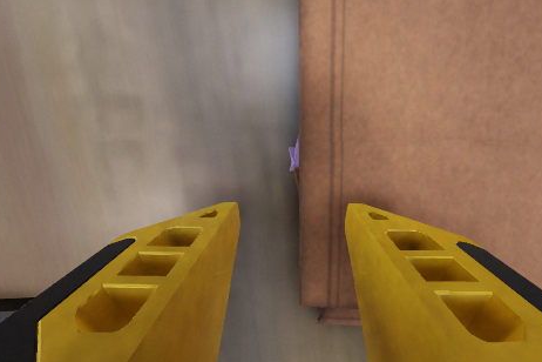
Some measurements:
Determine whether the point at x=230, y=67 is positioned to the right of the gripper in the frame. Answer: no
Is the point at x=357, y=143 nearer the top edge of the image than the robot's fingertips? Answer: yes
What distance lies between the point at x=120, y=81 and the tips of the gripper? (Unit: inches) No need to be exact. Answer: 4 inches
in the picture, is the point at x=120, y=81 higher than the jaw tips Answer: yes
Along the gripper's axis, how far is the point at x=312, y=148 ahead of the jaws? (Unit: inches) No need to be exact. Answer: 1 inch
